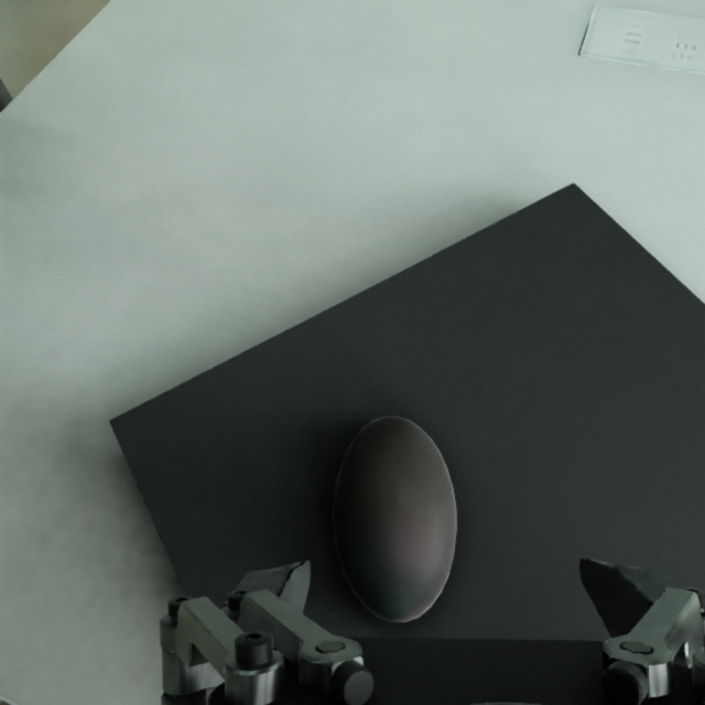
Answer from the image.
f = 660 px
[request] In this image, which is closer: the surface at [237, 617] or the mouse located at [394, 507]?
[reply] The surface at [237, 617].
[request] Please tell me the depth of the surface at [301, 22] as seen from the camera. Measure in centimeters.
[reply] It's roughly 60.8 centimeters from the lens.
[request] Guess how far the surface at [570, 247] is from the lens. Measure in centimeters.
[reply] About 40.6 centimeters from the camera.
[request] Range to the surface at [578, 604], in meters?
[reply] 0.303 meters.
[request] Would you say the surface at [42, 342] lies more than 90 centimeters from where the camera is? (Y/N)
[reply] N
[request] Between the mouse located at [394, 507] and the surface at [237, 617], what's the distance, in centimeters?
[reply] My estimate is 15.3 centimeters.
